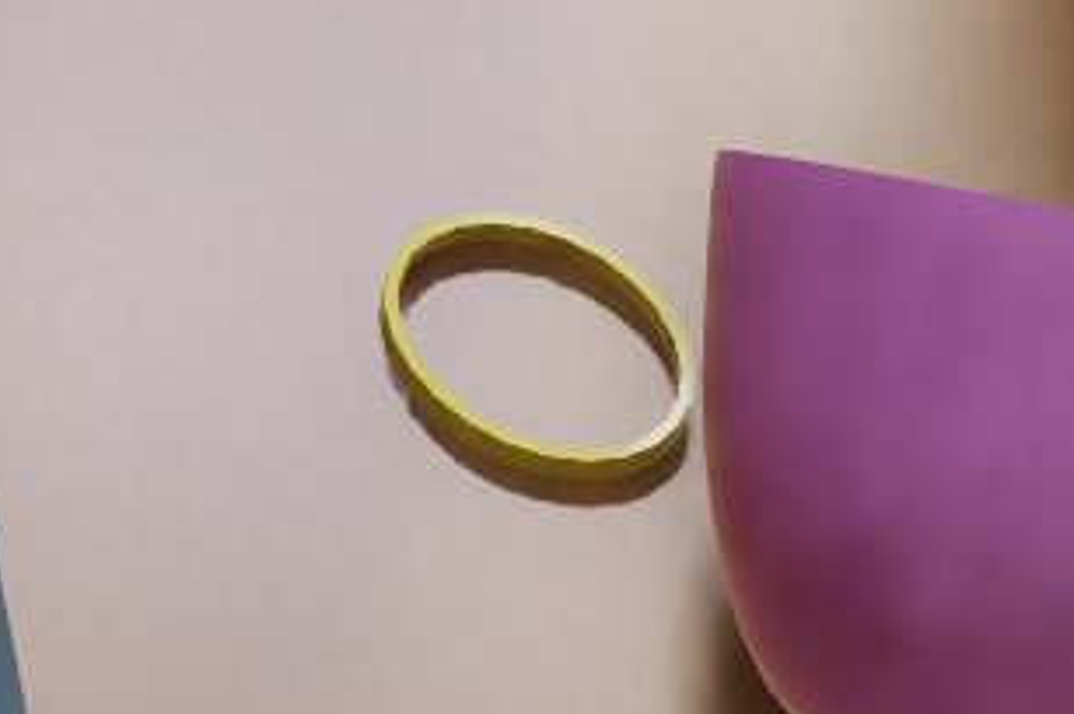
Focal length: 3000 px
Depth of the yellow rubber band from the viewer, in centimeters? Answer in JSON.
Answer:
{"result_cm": 16.0}
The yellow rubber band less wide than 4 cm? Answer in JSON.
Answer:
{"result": true}
